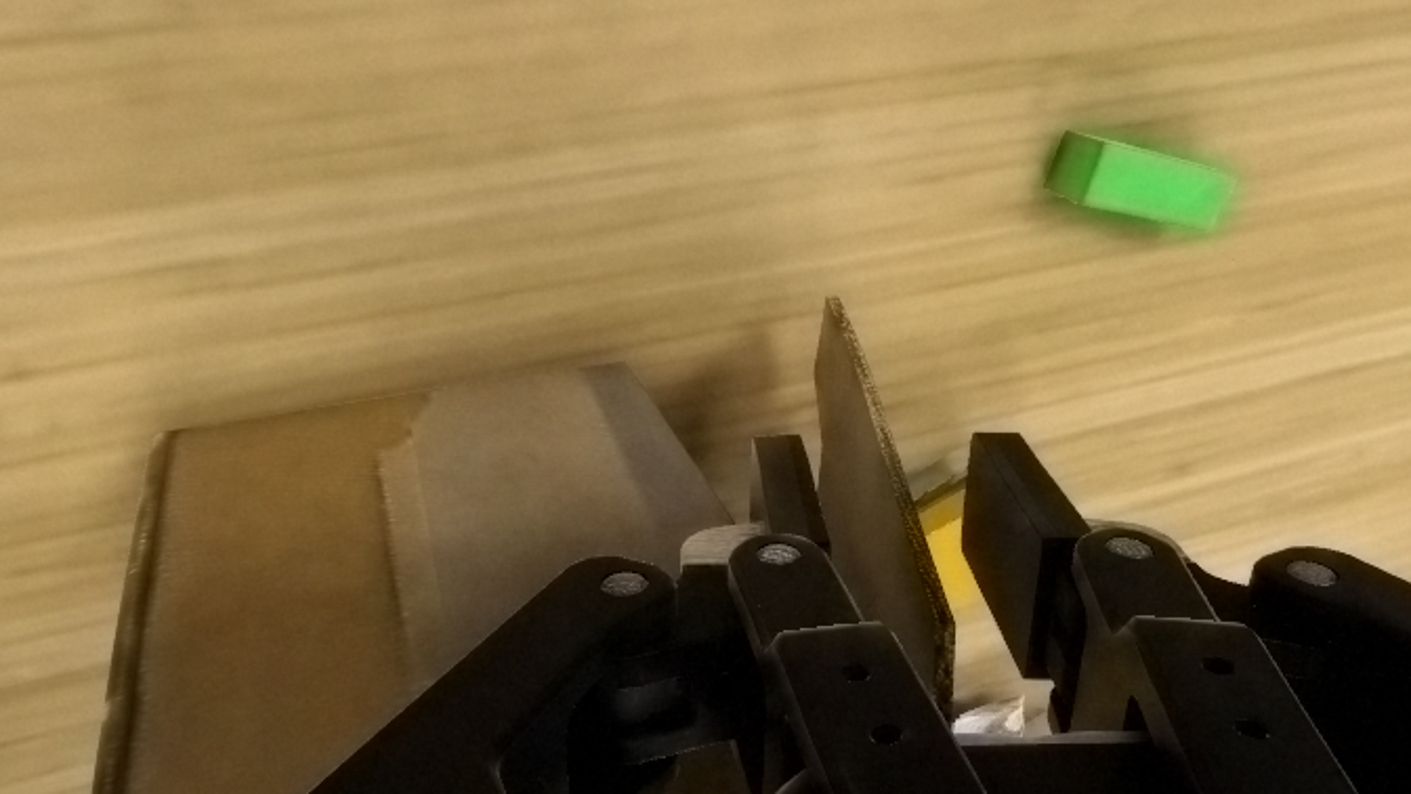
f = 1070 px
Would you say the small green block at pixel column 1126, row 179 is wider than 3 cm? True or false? false
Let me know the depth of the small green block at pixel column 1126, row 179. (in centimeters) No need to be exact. Depth: 27 cm.
